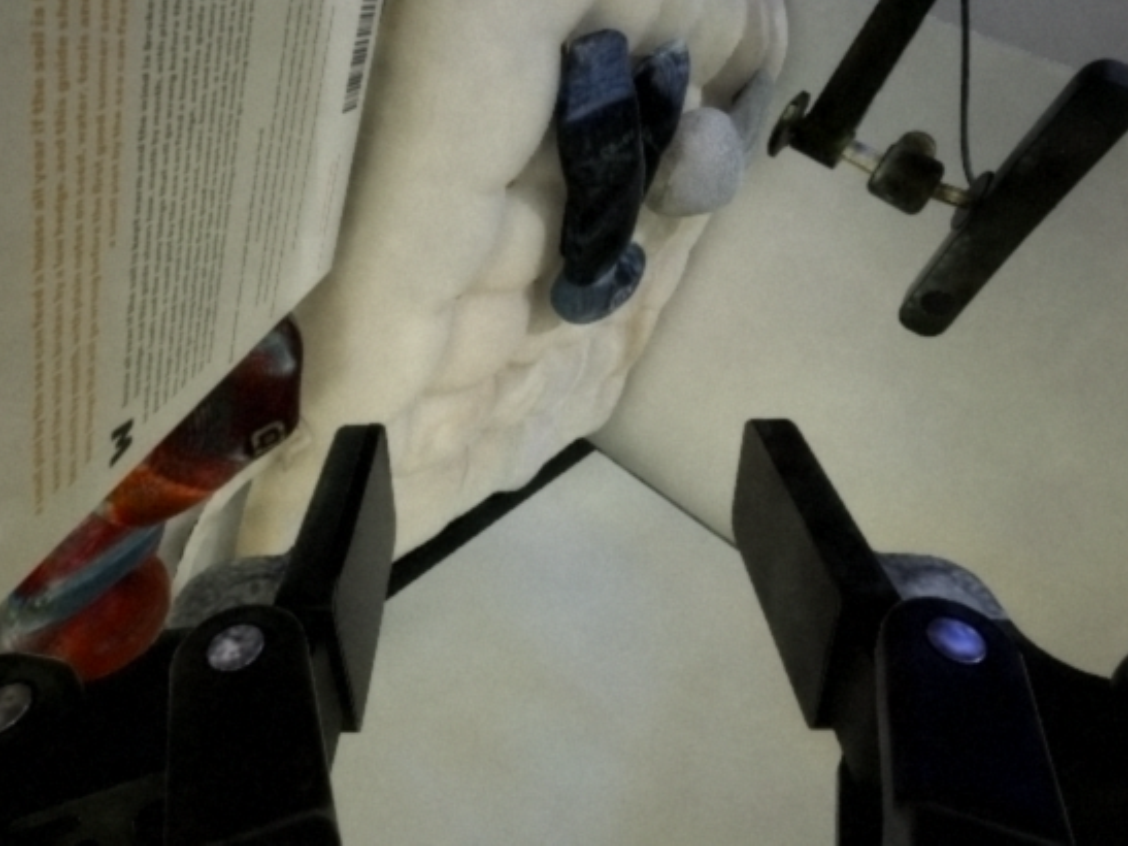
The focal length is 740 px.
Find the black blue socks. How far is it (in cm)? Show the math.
Location: (644, 102)
Edge pixels: (584, 323), (628, 55)
Apparent size = √((628 − 584)² + (323 − 55)²) = 272 px
True size ≈ 14.5 cm
Depth = focal length × true size / apparent size = 740 × 14.5 / 272 = 39.4 cm
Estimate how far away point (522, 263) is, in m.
0.387
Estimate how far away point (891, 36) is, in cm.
41.8
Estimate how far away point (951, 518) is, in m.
0.608
